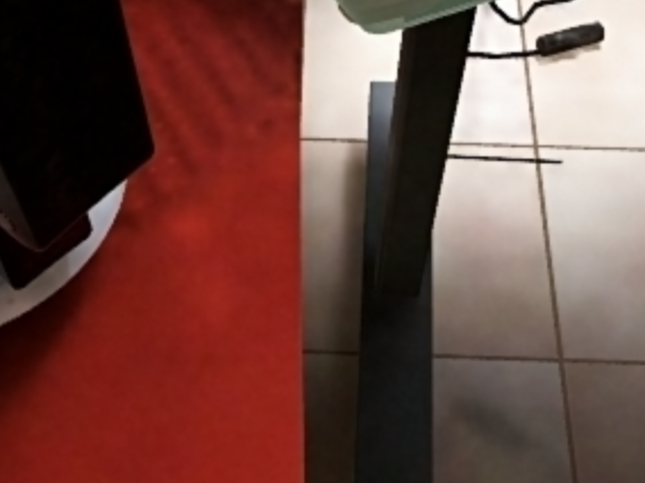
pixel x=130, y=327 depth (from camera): 24.9 centimetres
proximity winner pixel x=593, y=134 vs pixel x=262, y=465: Pixel x=262, y=465
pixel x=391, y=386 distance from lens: 112.8 centimetres
